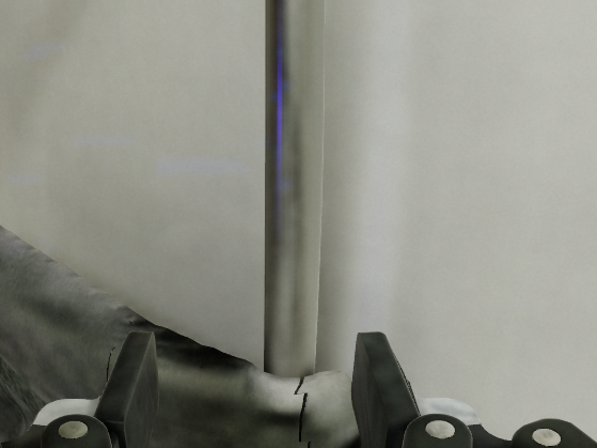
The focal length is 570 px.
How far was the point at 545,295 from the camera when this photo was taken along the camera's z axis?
22.8 cm

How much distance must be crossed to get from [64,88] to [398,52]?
0.274 metres

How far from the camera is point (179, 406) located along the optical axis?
20.8cm

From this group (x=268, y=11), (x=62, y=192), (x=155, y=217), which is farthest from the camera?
(x=62, y=192)

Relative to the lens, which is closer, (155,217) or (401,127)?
(401,127)

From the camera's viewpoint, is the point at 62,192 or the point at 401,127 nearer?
the point at 401,127

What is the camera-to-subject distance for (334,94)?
26.9cm

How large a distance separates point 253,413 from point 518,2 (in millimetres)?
193

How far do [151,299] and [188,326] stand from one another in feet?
0.123

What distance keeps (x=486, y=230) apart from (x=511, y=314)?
40 millimetres

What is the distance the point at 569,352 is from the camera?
22.5 centimetres

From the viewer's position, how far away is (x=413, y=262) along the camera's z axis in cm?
26.2

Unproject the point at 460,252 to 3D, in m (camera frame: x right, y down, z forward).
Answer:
(0.073, 0.014, 0.247)

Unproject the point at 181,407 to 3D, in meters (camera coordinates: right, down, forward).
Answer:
(-0.044, 0.072, 0.208)

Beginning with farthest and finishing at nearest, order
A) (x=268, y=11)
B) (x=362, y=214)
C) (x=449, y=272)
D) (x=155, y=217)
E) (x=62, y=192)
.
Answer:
(x=62, y=192)
(x=155, y=217)
(x=362, y=214)
(x=449, y=272)
(x=268, y=11)

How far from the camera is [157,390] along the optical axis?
13.3cm

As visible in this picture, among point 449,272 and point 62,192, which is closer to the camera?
point 449,272

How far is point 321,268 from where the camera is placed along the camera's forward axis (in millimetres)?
292

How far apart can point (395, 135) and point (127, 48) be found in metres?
0.198

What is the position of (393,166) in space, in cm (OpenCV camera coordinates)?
(4.4, -2.6, 25.8)

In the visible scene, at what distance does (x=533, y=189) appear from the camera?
0.732 feet

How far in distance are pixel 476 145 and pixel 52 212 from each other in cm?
34.6

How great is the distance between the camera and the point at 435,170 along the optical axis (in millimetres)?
247
